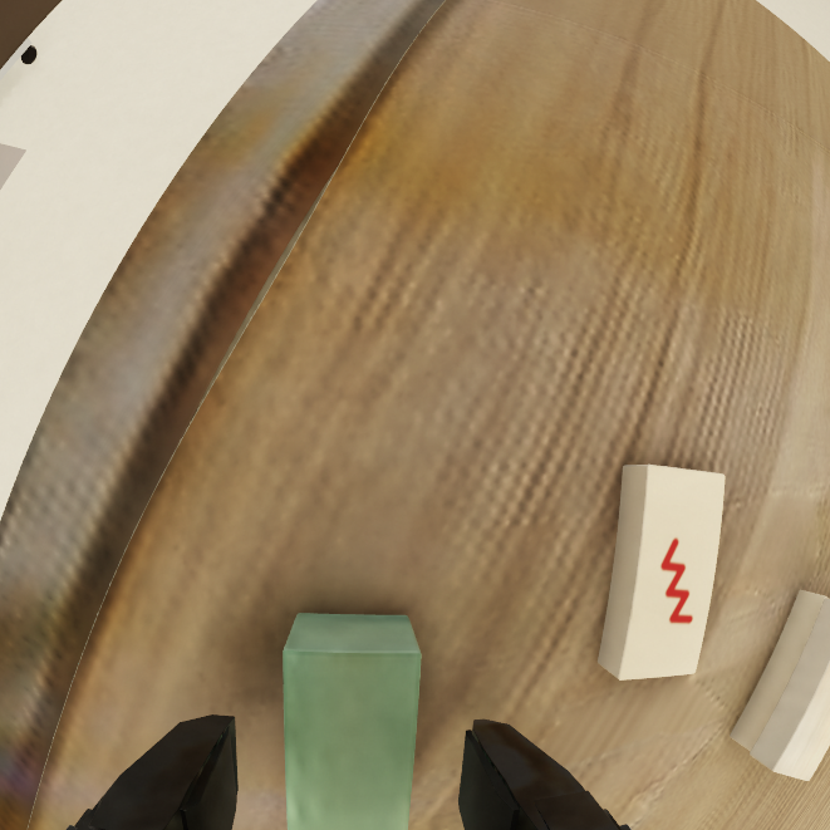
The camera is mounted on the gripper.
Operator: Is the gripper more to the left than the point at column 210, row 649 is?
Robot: no
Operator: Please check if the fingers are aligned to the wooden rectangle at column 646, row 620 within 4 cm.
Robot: no
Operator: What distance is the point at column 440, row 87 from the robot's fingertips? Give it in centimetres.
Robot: 20.1
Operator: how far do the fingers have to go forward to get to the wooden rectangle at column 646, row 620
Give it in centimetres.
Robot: 1.3
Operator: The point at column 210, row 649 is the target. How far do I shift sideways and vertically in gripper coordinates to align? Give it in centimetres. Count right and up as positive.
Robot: -3.9, 1.6
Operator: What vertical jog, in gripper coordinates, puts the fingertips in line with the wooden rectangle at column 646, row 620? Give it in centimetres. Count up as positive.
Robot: 2.6
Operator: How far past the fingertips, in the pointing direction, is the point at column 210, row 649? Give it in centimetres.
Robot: 3.1
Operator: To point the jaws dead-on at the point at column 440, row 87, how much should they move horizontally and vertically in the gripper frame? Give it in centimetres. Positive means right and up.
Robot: 3.1, 19.6
